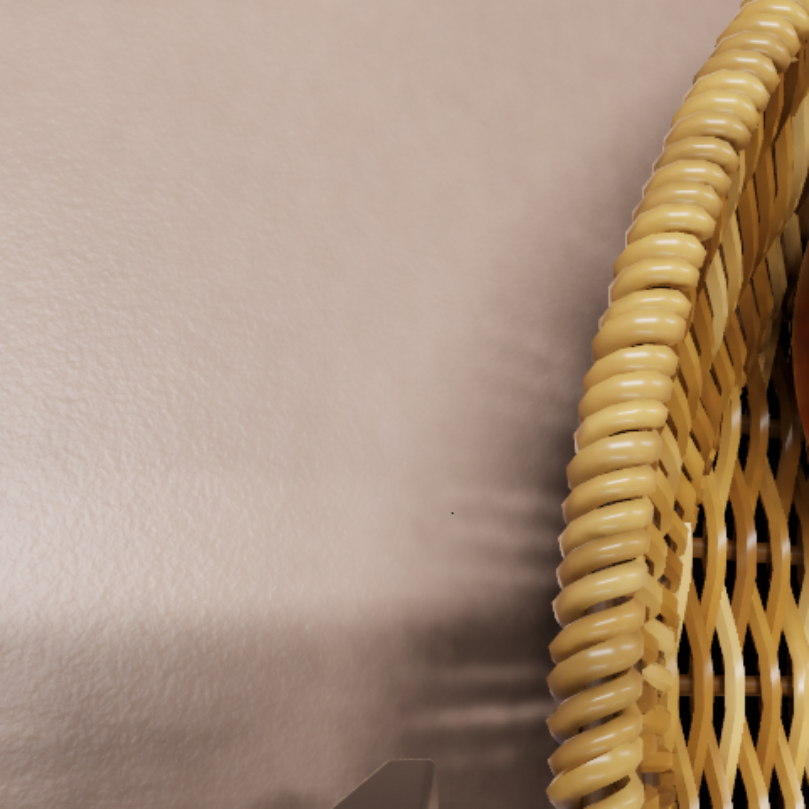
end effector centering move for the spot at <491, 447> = left by 0.011 metres, up by 0.020 metres
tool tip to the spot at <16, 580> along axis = 0.019 metres
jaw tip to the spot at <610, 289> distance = 0.045 metres
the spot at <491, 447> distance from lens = 0.151 metres
